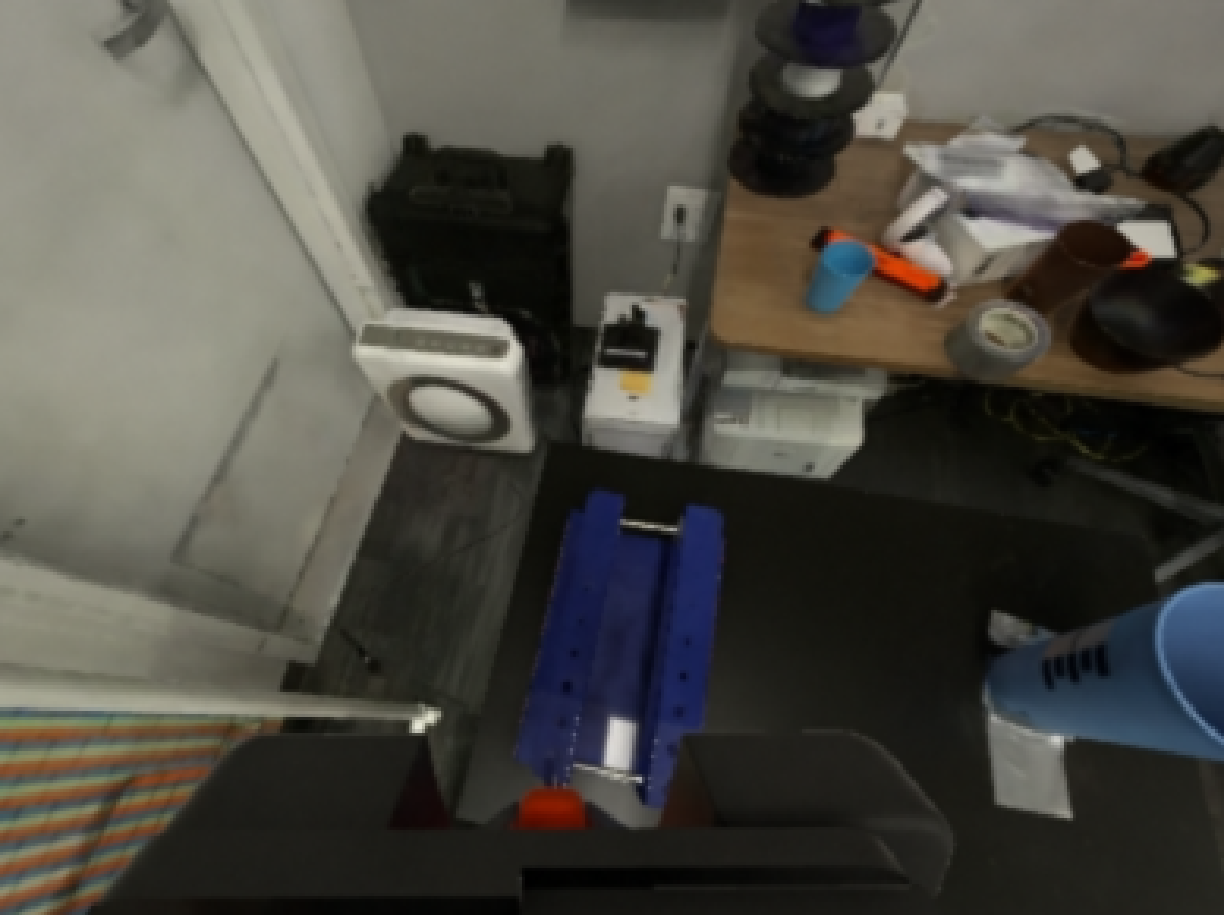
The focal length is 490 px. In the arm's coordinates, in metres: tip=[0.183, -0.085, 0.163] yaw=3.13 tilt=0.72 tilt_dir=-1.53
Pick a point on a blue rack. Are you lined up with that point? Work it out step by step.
Blue rack: at (630, 677)
Spot straight below the gripper: (563, 765)
Offset right in the picture ≈ 0.051 m
Offset up in the picture ≈ 0.055 m
Picture right, in the arm's axes = (cos(yaw), sin(yaw)) = (cos(3.13), sin(3.13)) = (-1.000, 0.012)
Picture up, in the arm's axes = (-sin(yaw), cos(yaw)) = (-0.012, -1.000)
Move = offset right · picture right + offset up · picture up = 0.051 · (-1.000, 0.012) + 0.055 · (-0.012, -1.000) = (-0.052, -0.054) m
Target = tip + move = (0.183, -0.085) + (-0.052, -0.054) = (0.131, -0.139) m
Length of the move = √((-0.052)² + (-0.054)²) = 0.075 m
Lined up (within 0.02 m)? 0.075 ≥ 0.02, so no
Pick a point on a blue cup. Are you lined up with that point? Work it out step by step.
Blue cup: at (1102, 674)
Spot straight below the gripper: (563, 765)
Offset right in the picture ≈ 0.302 m
Offset up in the picture ≈ 0.047 m
Picture right, in the arm's axes = (cos(yaw), sin(yaw)) = (cos(3.13), sin(3.13)) = (-1.000, 0.012)
Picture up, in the arm's axes = (-sin(yaw), cos(yaw)) = (-0.012, -1.000)
Move = offset right · picture right + offset up · picture up = 0.302 · (-1.000, 0.012) + 0.047 · (-0.012, -1.000) = (-0.303, -0.043) m
Target = tip + move = (0.183, -0.085) + (-0.303, -0.043) = (-0.120, -0.128) m
Length of the move = √((-0.303)² + (-0.043)²) = 0.306 m
Lined up (within 0.02 m)? 0.306 ≥ 0.02, so no
